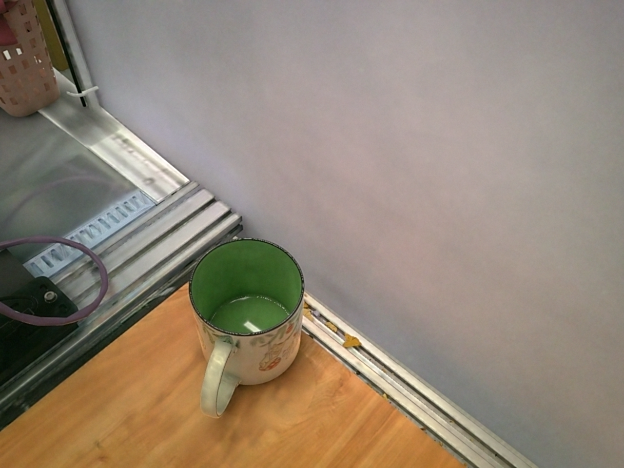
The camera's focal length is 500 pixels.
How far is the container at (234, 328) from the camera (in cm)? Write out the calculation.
Physical span ≈ 14.3 cm
Edge pixels: (241, 237), (256, 384)
Apparent span = √((256 − 241)² + (384 − 237)²) = 148 px
Depth = focal length × physical span ÷ apparent span = 500 × 14.3 ÷ 148 = 48.3 cm
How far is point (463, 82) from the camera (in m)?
0.316
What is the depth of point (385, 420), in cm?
48.2
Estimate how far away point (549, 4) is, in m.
0.256
